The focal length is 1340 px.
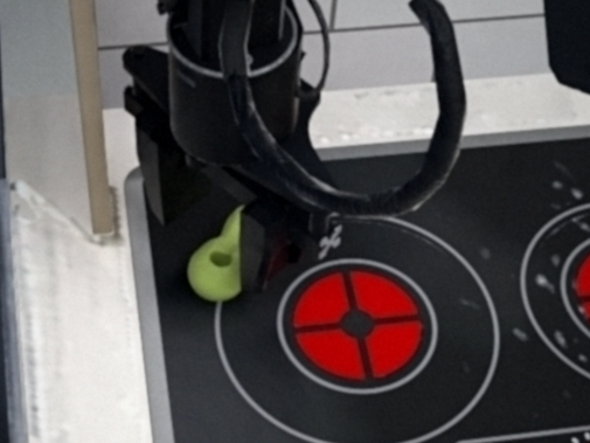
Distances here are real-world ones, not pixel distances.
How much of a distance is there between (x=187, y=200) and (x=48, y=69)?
0.641 meters

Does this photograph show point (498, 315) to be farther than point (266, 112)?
Yes

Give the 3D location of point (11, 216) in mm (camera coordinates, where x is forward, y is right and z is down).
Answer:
(546, -116, -2)

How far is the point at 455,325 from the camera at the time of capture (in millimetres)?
532

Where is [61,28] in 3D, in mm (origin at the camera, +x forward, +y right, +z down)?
(1101, -191, -158)

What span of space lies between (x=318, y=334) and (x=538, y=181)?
0.126m

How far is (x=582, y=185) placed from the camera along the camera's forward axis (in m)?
0.580

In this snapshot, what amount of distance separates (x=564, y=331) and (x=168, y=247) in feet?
0.533

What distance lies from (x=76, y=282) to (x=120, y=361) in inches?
1.64

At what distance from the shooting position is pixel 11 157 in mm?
573

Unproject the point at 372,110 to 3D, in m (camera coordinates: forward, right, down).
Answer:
(0.602, 0.034, -0.050)

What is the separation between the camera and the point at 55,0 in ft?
3.529

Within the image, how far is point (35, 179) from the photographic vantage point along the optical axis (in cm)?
56.6

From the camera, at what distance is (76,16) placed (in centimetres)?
45.4

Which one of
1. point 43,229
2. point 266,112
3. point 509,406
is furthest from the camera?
point 43,229

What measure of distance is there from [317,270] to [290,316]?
0.99 inches

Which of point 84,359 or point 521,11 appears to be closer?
point 84,359

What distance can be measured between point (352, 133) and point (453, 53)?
12.99 inches

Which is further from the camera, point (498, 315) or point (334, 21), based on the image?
point (334, 21)

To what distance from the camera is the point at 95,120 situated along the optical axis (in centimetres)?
49.6

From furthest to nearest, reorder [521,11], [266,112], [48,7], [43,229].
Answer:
[48,7], [521,11], [43,229], [266,112]

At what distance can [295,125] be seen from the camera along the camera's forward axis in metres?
0.470

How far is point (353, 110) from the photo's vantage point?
60.1 cm
